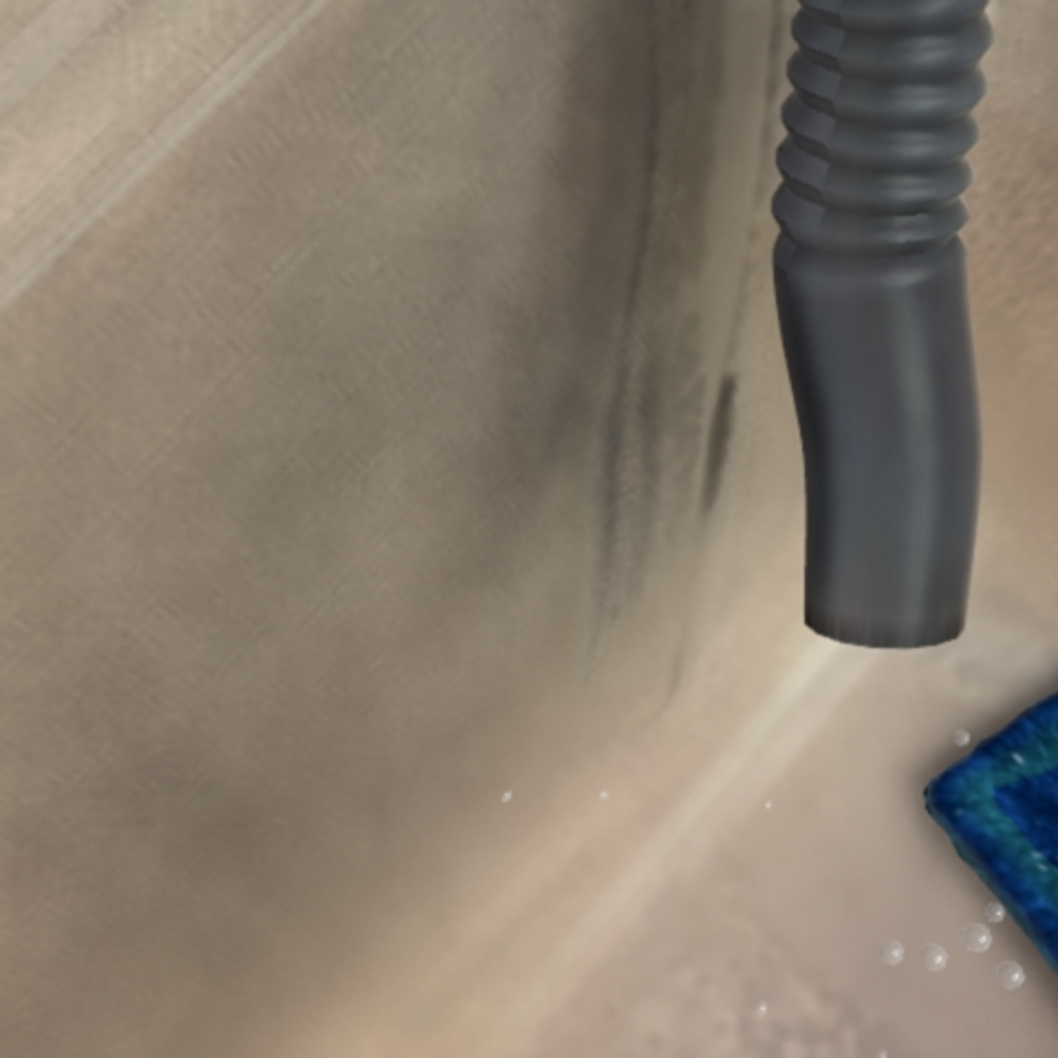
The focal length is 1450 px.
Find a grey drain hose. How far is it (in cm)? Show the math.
Pixel: (884, 225)
Edges: (778, 319), (972, 325)
Size in the image = √((972 − 778)² + (325 − 319)²) = 194 px
Real size ≈ 2.5 cm
Depth = focal length × real size ÷ size in the image = 1450 × 2.5 ÷ 194 = 18.7 cm
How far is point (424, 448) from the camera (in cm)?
21.7
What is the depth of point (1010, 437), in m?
0.339
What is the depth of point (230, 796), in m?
0.236
